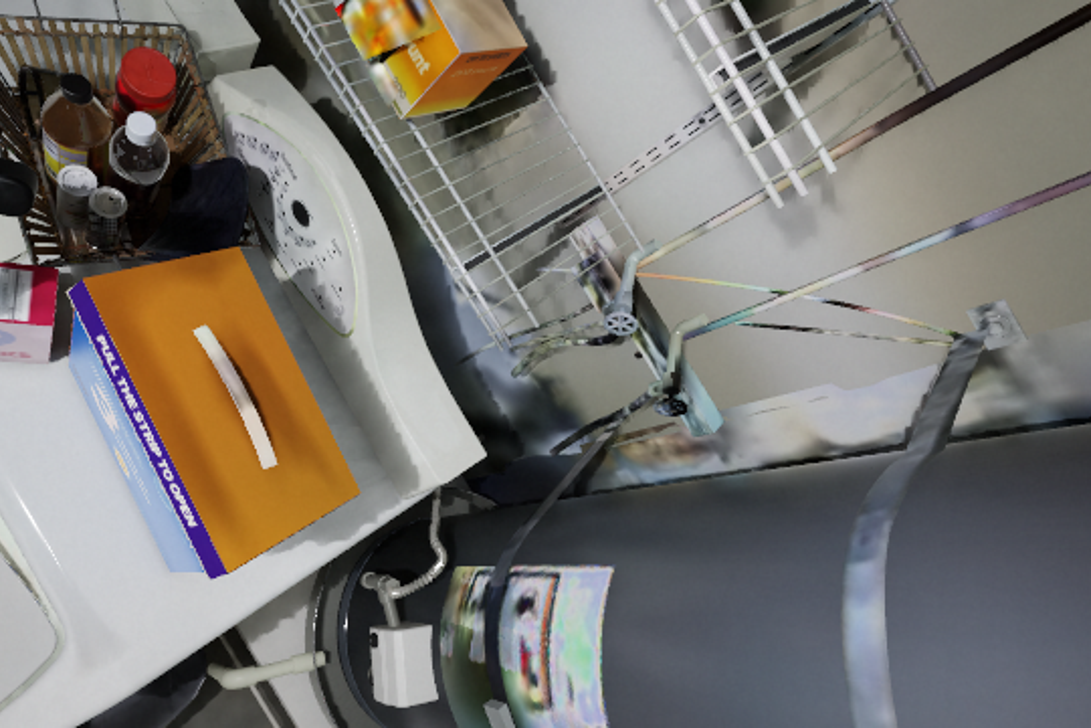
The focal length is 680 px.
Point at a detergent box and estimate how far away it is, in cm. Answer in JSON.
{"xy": [263, 456], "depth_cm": 63.2}
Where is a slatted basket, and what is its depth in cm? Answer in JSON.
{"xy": [67, 247], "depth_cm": 85.3}
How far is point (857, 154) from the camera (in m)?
0.751
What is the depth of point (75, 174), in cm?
79.6
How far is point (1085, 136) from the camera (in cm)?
61.5
